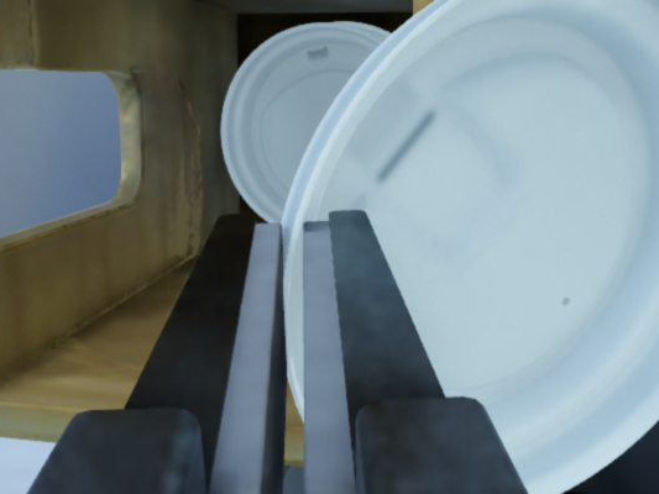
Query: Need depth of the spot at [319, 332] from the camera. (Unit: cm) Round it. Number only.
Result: 6
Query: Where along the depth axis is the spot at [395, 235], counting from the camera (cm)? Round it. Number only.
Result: 10
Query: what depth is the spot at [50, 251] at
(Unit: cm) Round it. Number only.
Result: 20
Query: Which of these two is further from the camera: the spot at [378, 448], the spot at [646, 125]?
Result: spot at [646, 125]
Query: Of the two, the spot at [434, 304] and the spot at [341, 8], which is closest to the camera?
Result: spot at [434, 304]
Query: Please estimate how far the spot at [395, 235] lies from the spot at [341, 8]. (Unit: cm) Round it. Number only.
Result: 23
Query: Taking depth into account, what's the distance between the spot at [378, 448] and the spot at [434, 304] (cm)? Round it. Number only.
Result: 8
